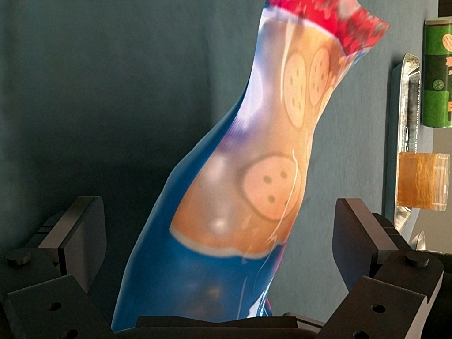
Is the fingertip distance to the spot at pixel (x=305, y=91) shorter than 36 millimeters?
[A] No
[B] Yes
A
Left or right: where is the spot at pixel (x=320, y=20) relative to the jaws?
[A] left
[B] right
B
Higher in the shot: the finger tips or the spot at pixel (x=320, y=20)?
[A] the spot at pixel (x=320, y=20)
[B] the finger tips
A
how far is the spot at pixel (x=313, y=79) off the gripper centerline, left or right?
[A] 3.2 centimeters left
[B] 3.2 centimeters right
B
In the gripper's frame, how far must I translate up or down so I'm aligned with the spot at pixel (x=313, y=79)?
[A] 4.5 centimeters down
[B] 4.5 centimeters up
B
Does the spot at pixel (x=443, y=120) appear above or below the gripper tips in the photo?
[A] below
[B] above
B
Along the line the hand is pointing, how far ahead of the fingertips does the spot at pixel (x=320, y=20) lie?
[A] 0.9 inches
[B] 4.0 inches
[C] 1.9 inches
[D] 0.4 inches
D
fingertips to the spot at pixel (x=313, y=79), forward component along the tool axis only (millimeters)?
16 millimeters
